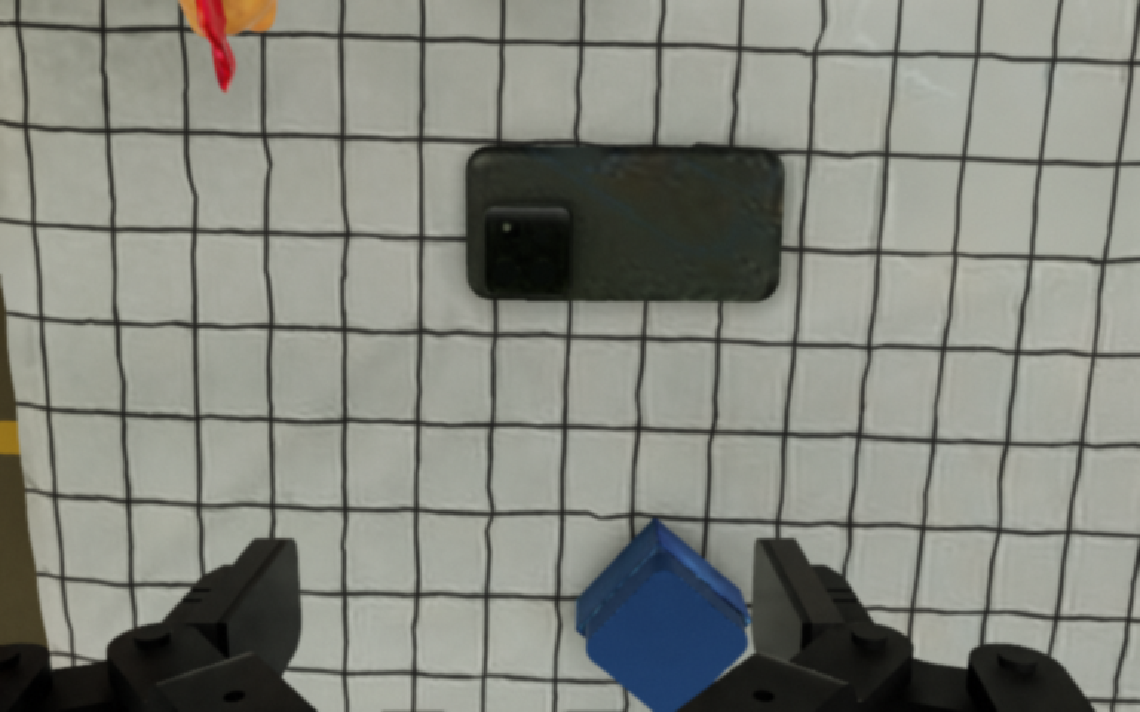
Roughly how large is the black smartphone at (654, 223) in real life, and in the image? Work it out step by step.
Physical span ≈ 15.4 cm
Endpoints: (466, 222), (782, 225)
Span in pixels = √((782 − 466)² + (225 − 222)²) = 316 px
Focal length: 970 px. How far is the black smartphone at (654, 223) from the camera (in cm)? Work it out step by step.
Distance from the camera = focal length × physical span / span in pixels = 970 × 15.4 / 316 = 47.3 cm
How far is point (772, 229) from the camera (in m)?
0.471
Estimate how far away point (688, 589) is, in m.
0.454
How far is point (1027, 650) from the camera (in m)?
0.130
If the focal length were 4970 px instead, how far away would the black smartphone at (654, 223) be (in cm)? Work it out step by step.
Distance from the camera = focal length × physical span / span in pixels = 4970 × 15.4 / 316 = 242.2 cm
